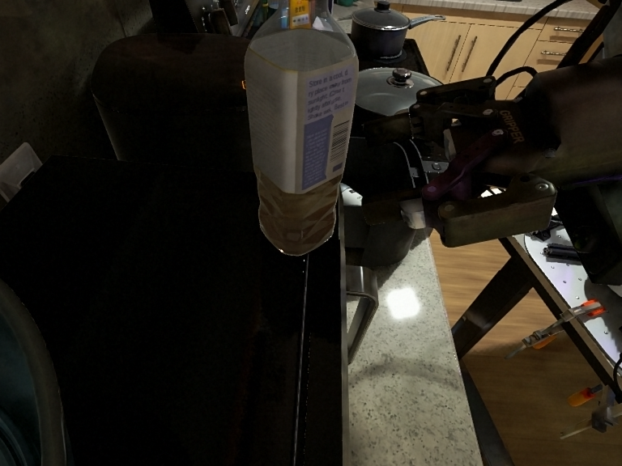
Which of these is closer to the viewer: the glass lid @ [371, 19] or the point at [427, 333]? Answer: the point at [427, 333]
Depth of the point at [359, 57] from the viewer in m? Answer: about 1.156 m
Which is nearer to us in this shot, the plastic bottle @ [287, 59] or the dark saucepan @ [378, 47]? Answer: the plastic bottle
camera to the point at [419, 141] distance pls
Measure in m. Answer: about 0.838 m
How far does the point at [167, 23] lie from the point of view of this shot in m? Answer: about 0.594 m
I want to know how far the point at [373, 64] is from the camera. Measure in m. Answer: about 1.128 m
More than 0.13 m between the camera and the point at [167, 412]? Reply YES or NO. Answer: YES
